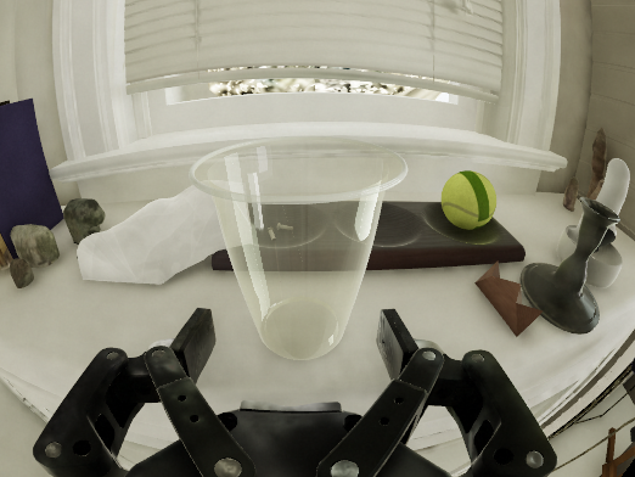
The camera is separated from the yellow tennis ball seen at 475,192 by 24 centimeters.
The real-world distance between the clear plastic cup seen at 322,269 and the grey stone seen at 37,254 is approximately 32 centimeters.
The depth of the surface at 49,286 exceeds that of the clear plastic cup seen at 322,269 by 8 centimeters.
The surface at 423,295 lies at roughly 20 centimeters from the camera.
The dark stone seen at 74,215 is at a depth of 23 centimeters.
